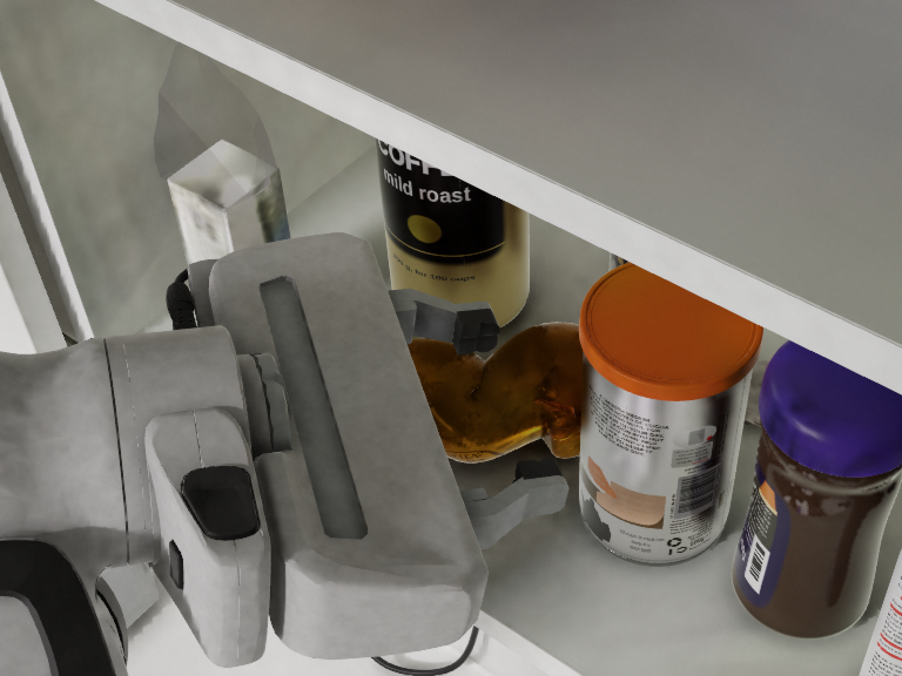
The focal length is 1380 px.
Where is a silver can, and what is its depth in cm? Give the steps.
Pixel: (681, 458)
Opposite edges: (580, 456), (736, 471)
Span in pixels = sqrt((736 - 580)**2 + (471 - 456)**2) = 157 px
True span ~ 7.0 cm
Distance = focal length * true span / span in pixels = 1380 * 7.0 / 157 = 61.5 cm
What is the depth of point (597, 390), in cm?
57.7
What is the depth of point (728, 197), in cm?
43.1
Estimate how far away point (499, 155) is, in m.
0.448
